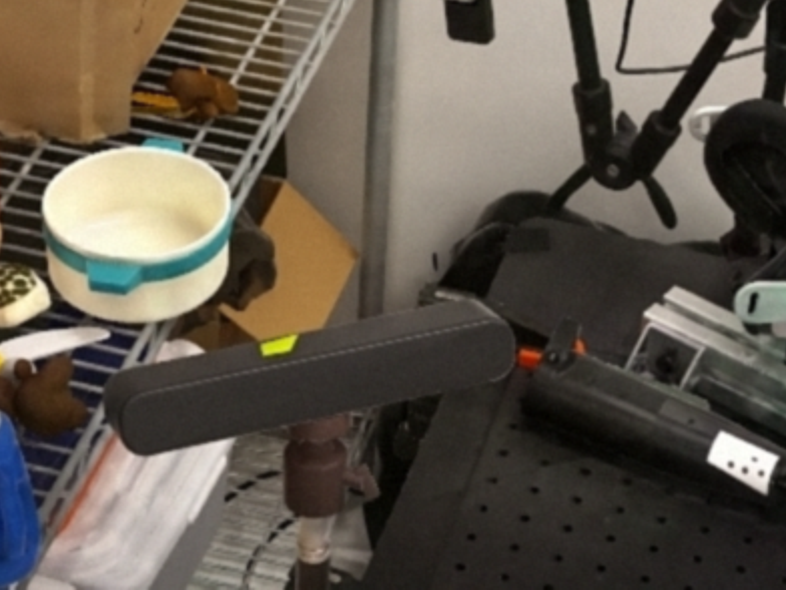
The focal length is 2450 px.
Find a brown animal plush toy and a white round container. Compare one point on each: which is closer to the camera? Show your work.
Brown animal plush toy: pixel (37, 396), depth: about 150.0 cm
White round container: pixel (151, 231), depth: about 169.9 cm
Comparison: 150.0 < 169.9
Closer: brown animal plush toy
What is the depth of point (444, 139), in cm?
239.0
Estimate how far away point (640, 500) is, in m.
1.441
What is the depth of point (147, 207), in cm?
170.8
